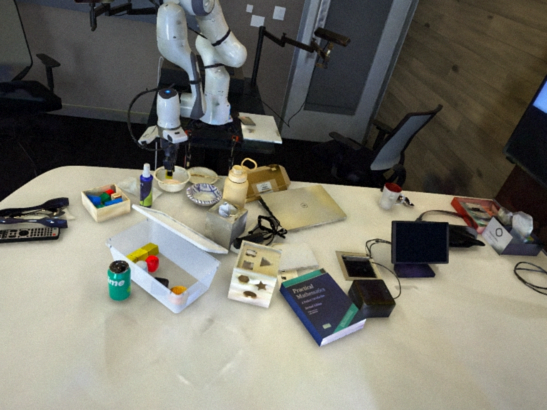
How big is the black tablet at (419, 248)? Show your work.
True size ~ 22.1 cm
Opposite edges: (419, 221), (419, 277)
Size in pixels = 277 - 221 = 56 px
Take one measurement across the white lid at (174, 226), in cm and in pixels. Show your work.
True size ~ 34.8 cm
Opposite edges: (138, 205), (221, 253)
Size in pixels = sqrt((221 - 138)**2 + (253 - 205)**2) = 96 px
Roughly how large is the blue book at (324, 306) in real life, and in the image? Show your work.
True size ~ 24.5 cm
Opposite edges: (301, 275), (345, 335)
Size in pixels = sqrt((345 - 301)**2 + (335 - 275)**2) = 74 px
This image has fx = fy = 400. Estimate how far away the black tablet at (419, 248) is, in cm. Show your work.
Distance from the camera = focal length * true size / size in pixels = 400 * 22.1 / 56 = 157.9 cm
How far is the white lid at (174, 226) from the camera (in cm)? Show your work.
Distance from the camera = focal length * true size / size in pixels = 400 * 34.8 / 96 = 145.0 cm
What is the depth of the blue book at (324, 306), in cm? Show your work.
Distance from the camera = focal length * true size / size in pixels = 400 * 24.5 / 74 = 132.4 cm
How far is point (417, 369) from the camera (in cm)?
121.5
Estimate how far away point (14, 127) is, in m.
2.820
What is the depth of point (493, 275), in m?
1.671
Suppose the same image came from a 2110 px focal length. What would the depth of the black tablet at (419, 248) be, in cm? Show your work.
Distance from the camera = focal length * true size / size in pixels = 2110 * 22.1 / 56 = 832.7 cm
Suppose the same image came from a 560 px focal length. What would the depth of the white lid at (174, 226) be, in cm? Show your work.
Distance from the camera = focal length * true size / size in pixels = 560 * 34.8 / 96 = 203.0 cm
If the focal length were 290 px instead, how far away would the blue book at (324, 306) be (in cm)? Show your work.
Distance from the camera = focal length * true size / size in pixels = 290 * 24.5 / 74 = 96.0 cm
